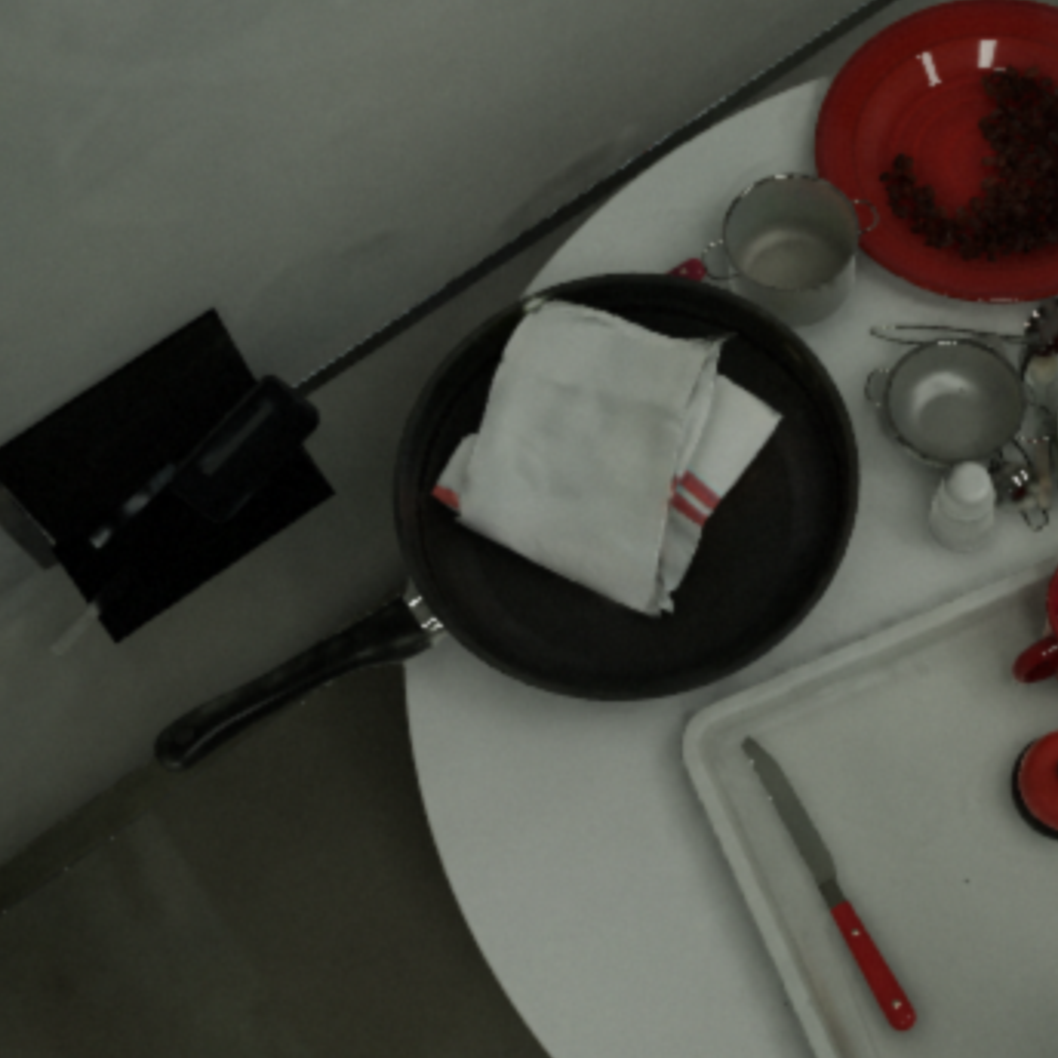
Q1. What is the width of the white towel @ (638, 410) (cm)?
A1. Around 18 cm, I'd say.

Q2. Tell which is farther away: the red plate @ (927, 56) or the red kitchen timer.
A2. The red plate is farther.

